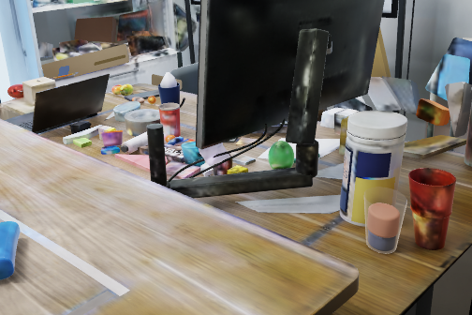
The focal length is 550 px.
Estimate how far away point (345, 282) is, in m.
0.718
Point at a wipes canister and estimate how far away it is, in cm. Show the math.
Position in the image: (374, 132)
Edges: (343, 165), (400, 171)
Apparent size = √((400 - 343)² + (171 - 165)²) = 57 px
Physical size ≈ 10.4 cm
Distance = focal length · physical size / apparent size = 550 · 10.4 / 57 = 100.4 cm
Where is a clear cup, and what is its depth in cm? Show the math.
Position in the image: (377, 216)
Edges: (385, 187), (385, 253)
Apparent size = 253 - 187 = 66 px
Physical size ≈ 12.2 cm
Distance = focal length · physical size / apparent size = 550 · 12.2 / 66 = 101.7 cm
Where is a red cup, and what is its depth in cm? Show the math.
Position in the image: (441, 189)
Edges: (432, 167), (432, 250)
Apparent size = 250 - 167 = 83 px
Physical size ≈ 14.7 cm
Distance = focal length · physical size / apparent size = 550 · 14.7 / 83 = 97.4 cm
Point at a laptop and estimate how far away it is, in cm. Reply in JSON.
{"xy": [51, 110], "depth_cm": 169.8}
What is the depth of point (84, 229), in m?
0.905
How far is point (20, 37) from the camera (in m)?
2.795
